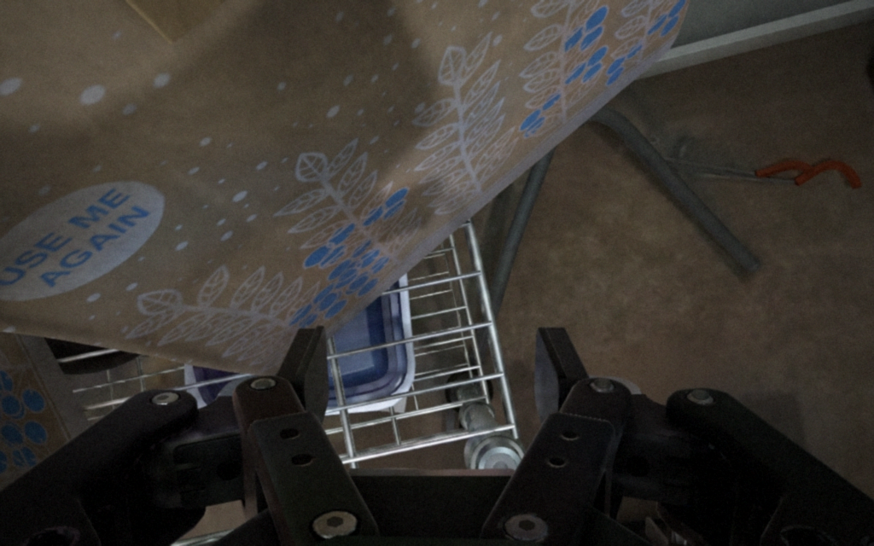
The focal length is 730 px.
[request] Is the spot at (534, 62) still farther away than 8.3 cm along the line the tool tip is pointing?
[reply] Yes.
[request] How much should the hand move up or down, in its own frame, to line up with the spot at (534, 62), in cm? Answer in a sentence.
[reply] The gripper's vertical error to the spot at (534, 62), expressed in its own frame, is 7.7 cm up.
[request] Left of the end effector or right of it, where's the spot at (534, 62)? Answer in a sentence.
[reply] To grasp the spot at (534, 62), the jaws have to slide right.
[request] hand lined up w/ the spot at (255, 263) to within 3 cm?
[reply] No.
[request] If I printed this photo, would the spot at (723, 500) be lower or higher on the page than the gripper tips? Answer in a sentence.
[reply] In the photo, the spot at (723, 500) appears lower than the gripper tips.
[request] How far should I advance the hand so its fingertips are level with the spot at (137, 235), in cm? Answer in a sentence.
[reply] In the pointing direction, the distance still to close between the jaws and the spot at (137, 235) is 1.2 cm.
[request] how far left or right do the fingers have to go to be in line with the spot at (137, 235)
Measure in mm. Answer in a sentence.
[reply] The TCP must translate sideways to align with the spot at (137, 235), by 82 mm to the left.
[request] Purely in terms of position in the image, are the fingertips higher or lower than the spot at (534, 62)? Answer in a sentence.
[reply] The fingertips are lower in the image.
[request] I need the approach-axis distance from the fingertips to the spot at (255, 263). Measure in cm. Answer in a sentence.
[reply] The forward offset of the spot at (255, 263) from the gripper's fingertips along the approach axis is 7.4 cm.
